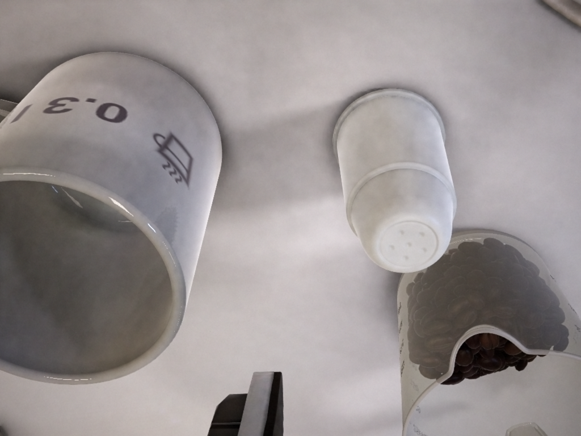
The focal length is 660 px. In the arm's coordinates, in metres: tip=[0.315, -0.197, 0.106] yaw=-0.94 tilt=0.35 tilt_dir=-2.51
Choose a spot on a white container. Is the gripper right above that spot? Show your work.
White container: pixel (390, 137)
Spot straight below the gripper: (424, 243)
Offset right in the image ≈ -0.008 m
Offset up in the image ≈ 0.019 m
Image right, in the arm's axes = (cos(yaw), sin(yaw)) = (cos(-0.94), sin(-0.94)) = (0.590, -0.808)
Image up, in the arm's axes = (-sin(yaw), cos(yaw)) = (0.808, 0.590)
Move = offset right * image right + offset up * image up = -0.008 * (0.590, -0.808) + 0.019 * (0.808, 0.590) = (0.011, 0.018) m
Goal = tip + move = (0.315, -0.197) + (0.011, 0.018) = (0.326, -0.179) m
Length of the move = sqrt(0.011^2 + 0.018^2) = 0.021 m
Lined up (within 0.02 m)? 0.021 >= 0.02, so no
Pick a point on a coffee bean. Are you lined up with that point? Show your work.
Coffee bean: pixel (485, 364)
Spot straight below the gripper: (424, 243)
Offset right in the image ≈ 0.036 m
Offset up in the image ≈ -0.085 m
Image right, in the arm's axes = (cos(yaw), sin(yaw)) = (cos(-0.94), sin(-0.94)) = (0.590, -0.808)
Image up, in the arm's axes = (-sin(yaw), cos(yaw)) = (0.808, 0.590)
Move = offset right * image right + offset up * image up = 0.036 * (0.590, -0.808) + (-0.085) * (0.808, 0.590) = (-0.047, -0.079) m
Goal = tip + move = (0.315, -0.197) + (-0.047, -0.079) = (0.268, -0.276) m
Length of the move = sqrt((-0.047)^2 + (-0.079)^2) = 0.092 m
Lined up (within 0.02 m)? 0.092 >= 0.02, so no
